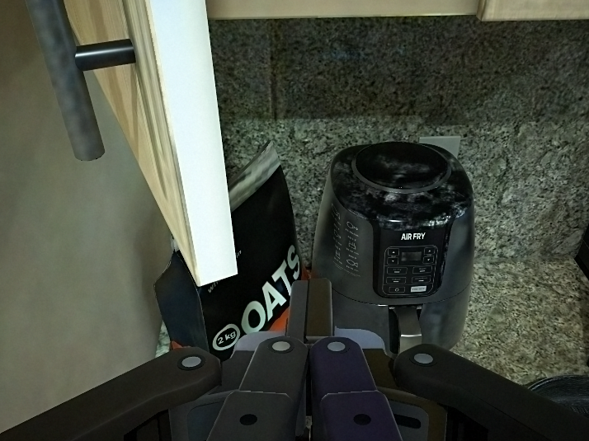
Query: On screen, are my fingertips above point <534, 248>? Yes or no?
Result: No.
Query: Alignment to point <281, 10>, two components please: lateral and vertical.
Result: Left by 0.033 m and up by 0.114 m.
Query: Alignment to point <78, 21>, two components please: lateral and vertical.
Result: Left by 0.183 m and up by 0.097 m.
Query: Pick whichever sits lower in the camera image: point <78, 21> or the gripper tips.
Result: The gripper tips.
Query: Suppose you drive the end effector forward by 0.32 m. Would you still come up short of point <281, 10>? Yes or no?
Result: Yes.
